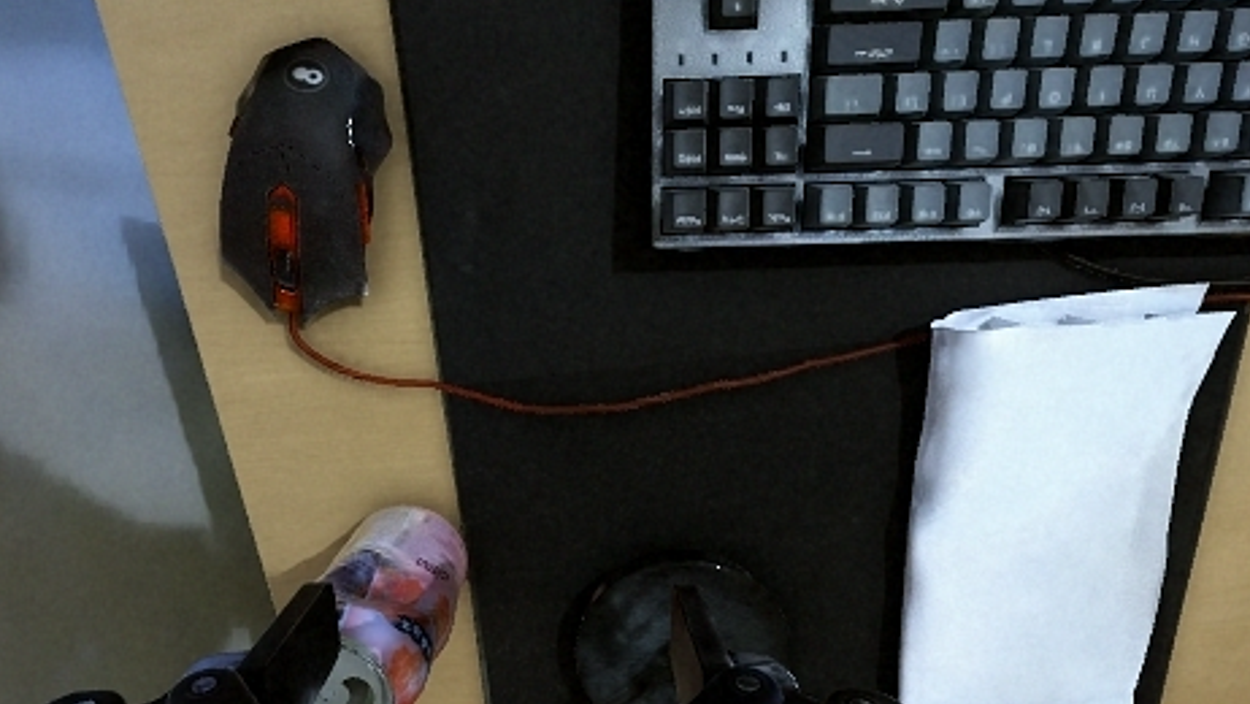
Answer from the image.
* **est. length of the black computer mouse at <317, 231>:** 0.122 metres
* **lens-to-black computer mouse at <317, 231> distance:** 0.280 metres
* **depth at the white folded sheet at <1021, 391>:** 0.290 metres
